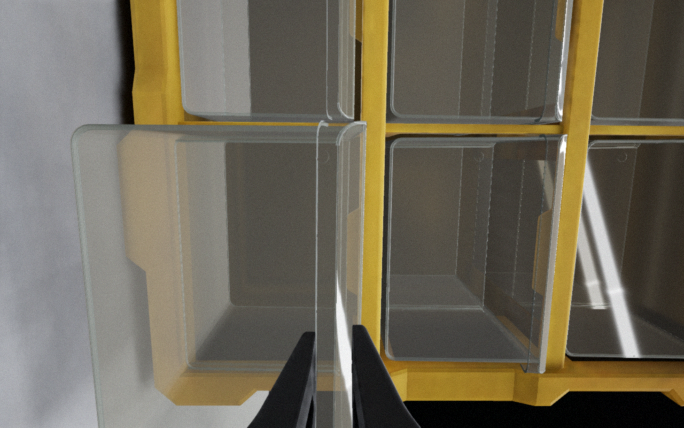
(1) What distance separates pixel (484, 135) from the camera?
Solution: 296 mm
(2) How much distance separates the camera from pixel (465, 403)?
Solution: 1411 mm
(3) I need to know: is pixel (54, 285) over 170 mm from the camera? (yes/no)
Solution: No
